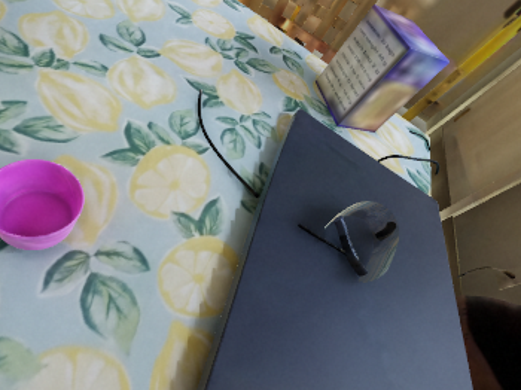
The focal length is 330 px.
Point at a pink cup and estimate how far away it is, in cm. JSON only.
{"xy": [30, 189], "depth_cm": 23.8}
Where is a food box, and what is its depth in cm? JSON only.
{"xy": [402, 55], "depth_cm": 38.5}
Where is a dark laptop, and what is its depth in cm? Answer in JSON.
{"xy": [389, 372], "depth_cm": 25.2}
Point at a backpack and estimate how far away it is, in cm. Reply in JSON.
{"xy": [512, 346], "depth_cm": 80.9}
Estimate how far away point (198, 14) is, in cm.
49.9
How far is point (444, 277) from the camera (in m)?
0.344
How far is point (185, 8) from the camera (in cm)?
49.3
